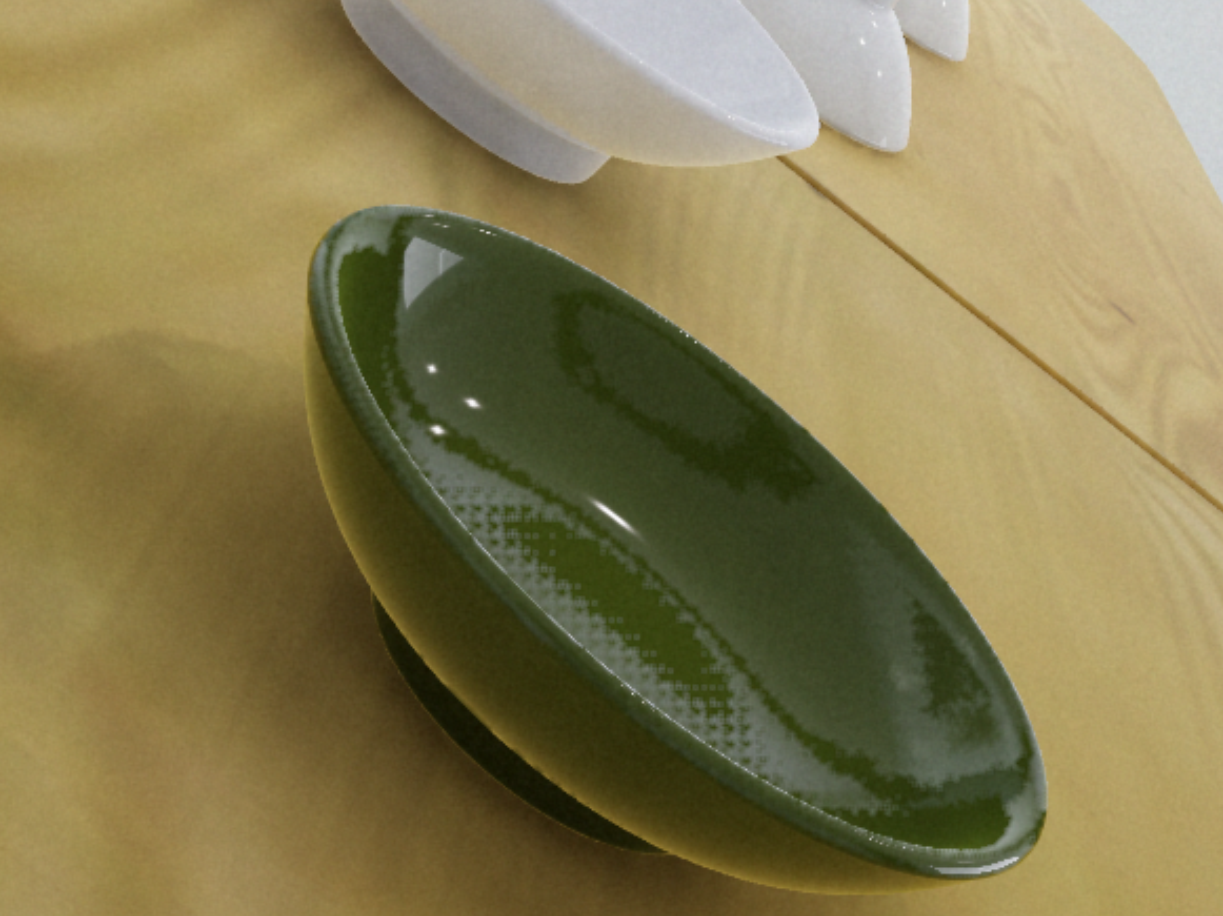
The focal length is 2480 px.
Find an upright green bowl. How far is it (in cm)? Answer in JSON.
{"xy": [550, 417], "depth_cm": 26.9}
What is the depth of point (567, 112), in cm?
35.3
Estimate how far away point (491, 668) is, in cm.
20.6
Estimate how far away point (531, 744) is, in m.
0.21
